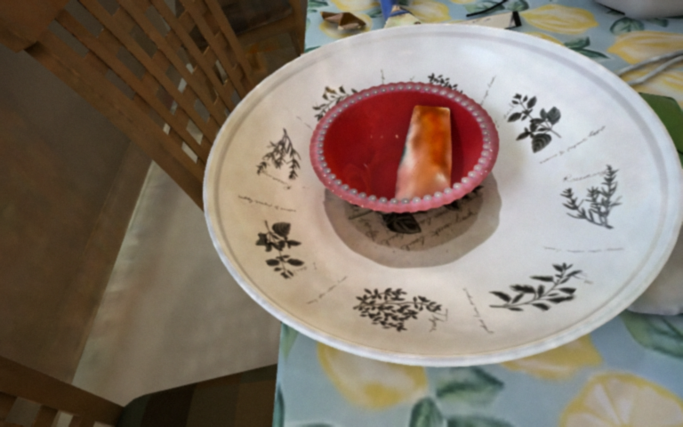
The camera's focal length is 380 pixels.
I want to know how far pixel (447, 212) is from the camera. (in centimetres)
The camera is separated from pixel (447, 212) by 31.8 cm.

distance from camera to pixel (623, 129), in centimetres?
Pixel (623, 129) has a depth from the camera of 27.9 cm.

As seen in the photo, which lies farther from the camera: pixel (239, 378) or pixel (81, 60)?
Comparing how far pixel (239, 378) and pixel (81, 60) are from the camera, the farther is pixel (239, 378).

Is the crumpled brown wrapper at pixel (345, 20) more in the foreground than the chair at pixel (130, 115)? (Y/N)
N

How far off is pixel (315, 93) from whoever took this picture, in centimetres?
Along the camera's viewing axis, pixel (315, 93) is 38.0 cm out.

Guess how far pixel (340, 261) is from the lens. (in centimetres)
The depth of pixel (340, 261) is 29.5 cm.

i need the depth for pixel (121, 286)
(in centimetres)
Pixel (121, 286) is at a depth of 124.5 cm.

